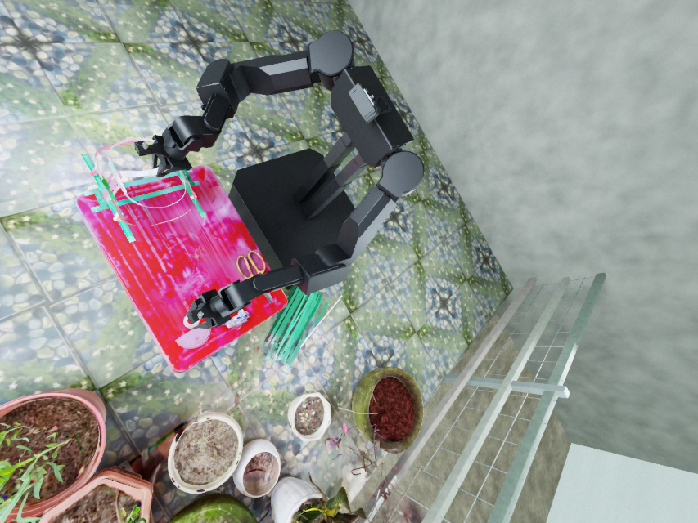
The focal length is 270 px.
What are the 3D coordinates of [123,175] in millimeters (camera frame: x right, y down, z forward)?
(-610, -234, 683)

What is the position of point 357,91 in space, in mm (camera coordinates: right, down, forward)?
(17, -440, 707)

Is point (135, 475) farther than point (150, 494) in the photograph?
Yes

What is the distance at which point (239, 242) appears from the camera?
98.1 centimetres

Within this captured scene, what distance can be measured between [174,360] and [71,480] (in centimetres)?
52.7

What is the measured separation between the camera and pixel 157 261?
2.690 ft

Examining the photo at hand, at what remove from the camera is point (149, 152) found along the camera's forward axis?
65.1 centimetres

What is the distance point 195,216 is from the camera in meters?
0.918

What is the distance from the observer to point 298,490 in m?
1.121

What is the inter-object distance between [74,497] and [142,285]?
2.113ft

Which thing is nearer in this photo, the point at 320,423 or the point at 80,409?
the point at 80,409

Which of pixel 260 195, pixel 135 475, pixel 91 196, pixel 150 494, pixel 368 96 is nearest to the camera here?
pixel 368 96

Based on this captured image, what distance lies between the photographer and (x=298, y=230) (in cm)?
141.3

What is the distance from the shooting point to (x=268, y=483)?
121.5 centimetres

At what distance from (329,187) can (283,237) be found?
34.8 cm

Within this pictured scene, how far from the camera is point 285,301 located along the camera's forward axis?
40.21 inches

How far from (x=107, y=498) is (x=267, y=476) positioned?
2.129 feet

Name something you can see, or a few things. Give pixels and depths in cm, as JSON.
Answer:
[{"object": "terracotta hexagonal pot", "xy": [132, 497], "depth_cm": 80.8}, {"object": "white pot", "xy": [298, 498], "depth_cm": 107.2}, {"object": "mossy planter", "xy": [394, 427], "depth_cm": 148.7}]
